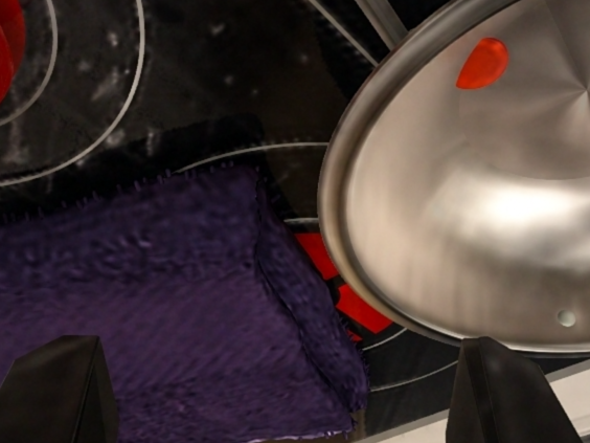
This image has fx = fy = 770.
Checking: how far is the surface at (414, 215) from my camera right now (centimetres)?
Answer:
about 15.1 cm
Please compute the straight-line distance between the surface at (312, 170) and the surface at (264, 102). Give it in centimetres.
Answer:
about 2.1 cm
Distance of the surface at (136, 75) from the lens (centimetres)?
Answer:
about 14.0 cm
